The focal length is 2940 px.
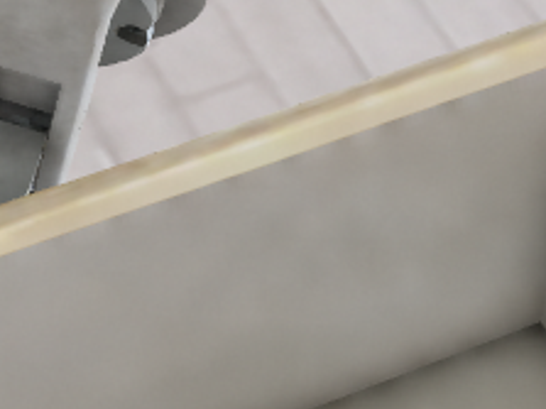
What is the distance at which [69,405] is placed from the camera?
2.638 ft

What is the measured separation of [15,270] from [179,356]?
0.080m

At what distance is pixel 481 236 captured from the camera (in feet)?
2.752

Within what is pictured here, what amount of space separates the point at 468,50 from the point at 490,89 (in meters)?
0.014

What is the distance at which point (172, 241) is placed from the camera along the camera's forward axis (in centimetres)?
77.0

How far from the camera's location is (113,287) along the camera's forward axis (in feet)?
2.536

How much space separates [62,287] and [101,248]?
1.5 cm

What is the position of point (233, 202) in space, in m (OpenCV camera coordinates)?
(-0.010, -0.001, 0.769)

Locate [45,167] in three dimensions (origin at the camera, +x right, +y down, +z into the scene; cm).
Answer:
(-6.4, -1.0, 82.6)

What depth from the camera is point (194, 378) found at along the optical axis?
823mm

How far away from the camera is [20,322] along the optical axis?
76.5cm

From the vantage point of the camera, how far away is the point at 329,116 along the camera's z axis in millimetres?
776

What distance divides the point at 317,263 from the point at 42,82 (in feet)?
0.296

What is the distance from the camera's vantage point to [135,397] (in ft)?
2.680

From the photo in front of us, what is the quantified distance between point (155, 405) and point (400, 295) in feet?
0.254

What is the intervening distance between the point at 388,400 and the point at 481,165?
92mm

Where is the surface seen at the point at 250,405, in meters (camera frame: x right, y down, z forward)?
(-0.006, 0.058, 0.848)

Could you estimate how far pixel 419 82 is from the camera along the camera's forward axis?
785mm
